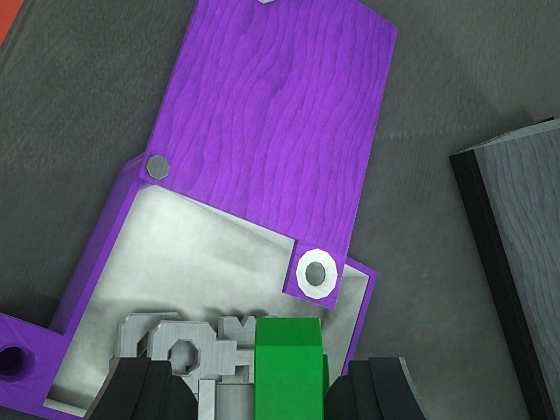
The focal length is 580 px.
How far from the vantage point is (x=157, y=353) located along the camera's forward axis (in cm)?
20.2

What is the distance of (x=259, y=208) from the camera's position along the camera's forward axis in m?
0.215

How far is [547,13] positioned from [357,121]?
0.217m

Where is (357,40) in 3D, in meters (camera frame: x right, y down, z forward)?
(0.033, -0.073, 0.249)

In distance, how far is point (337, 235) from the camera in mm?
232

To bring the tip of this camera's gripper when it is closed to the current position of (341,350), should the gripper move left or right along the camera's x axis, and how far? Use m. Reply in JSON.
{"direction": "right", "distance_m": 0.029}

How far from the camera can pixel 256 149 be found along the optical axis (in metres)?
0.217

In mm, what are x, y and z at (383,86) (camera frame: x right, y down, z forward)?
(45, -54, 254)

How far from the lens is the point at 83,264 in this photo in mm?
200

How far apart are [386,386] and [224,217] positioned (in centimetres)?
13.7

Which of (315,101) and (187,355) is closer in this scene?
(187,355)

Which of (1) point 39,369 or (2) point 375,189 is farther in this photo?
(2) point 375,189

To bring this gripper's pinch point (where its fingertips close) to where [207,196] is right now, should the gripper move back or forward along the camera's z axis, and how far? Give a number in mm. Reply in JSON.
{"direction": "forward", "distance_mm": 85}

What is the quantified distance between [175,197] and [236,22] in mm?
71

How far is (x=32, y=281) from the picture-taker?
202 mm

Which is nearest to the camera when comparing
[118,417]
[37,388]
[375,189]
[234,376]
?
[118,417]

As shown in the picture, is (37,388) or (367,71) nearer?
(37,388)

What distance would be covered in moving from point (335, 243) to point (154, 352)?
8.1cm

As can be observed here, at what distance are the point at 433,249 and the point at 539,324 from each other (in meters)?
0.072

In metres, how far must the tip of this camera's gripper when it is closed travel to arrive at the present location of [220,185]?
0.101

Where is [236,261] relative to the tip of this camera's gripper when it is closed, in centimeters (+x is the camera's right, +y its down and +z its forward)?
(-1.4, -1.7, 11.7)

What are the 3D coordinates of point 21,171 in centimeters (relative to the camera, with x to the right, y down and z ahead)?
(-9.1, -1.4, 20.4)

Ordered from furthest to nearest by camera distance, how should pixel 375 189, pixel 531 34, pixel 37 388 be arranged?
pixel 531 34 > pixel 375 189 > pixel 37 388

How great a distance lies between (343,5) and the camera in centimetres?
24.7

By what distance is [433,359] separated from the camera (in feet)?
0.969

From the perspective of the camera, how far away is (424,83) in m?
0.313

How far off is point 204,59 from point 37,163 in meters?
0.071
